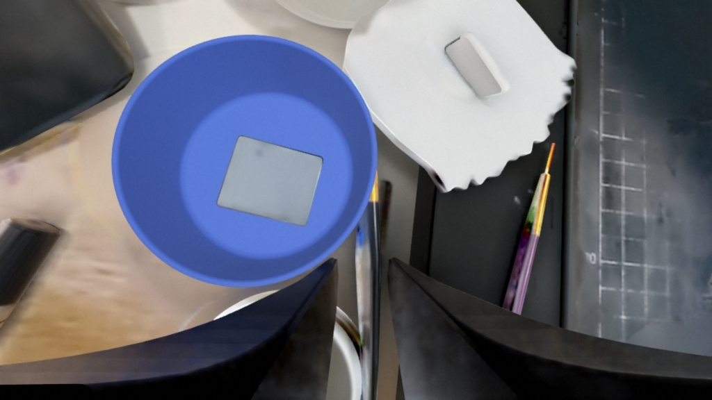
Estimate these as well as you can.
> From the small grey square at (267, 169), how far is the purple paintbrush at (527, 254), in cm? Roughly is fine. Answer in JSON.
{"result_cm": 10}
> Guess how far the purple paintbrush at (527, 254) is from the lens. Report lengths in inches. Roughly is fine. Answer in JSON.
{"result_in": 4}
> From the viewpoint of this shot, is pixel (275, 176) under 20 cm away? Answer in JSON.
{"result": true}
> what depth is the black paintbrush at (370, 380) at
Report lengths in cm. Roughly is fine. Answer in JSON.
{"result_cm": 11}
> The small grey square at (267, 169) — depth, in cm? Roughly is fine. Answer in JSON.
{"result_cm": 12}
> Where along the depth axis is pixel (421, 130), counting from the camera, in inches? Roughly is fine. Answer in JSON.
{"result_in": 4}
